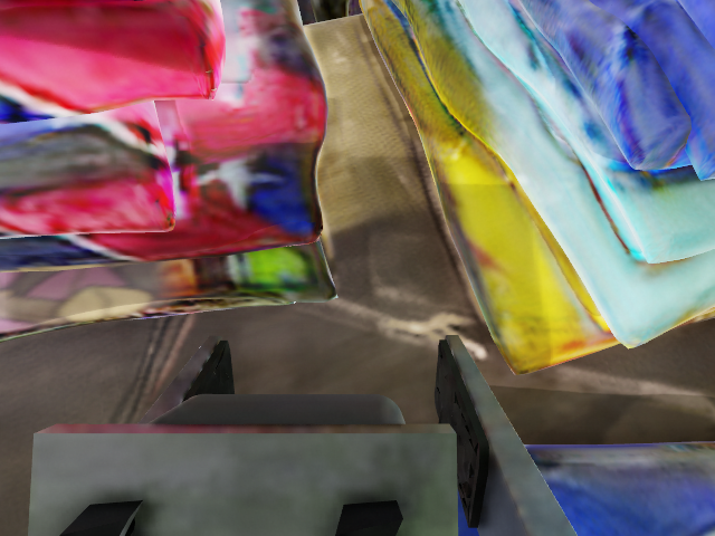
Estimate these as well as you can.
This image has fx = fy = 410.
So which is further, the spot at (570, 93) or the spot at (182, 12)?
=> The spot at (570, 93) is deeper.
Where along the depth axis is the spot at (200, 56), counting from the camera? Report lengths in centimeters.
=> It's about 6.6 centimetres away.
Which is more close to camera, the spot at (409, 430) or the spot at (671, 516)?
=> Going with the spot at (409, 430).
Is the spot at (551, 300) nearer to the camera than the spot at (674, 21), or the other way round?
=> Going with the spot at (674, 21).
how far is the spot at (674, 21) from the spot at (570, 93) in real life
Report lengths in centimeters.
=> Around 3.3 centimetres, point to point.
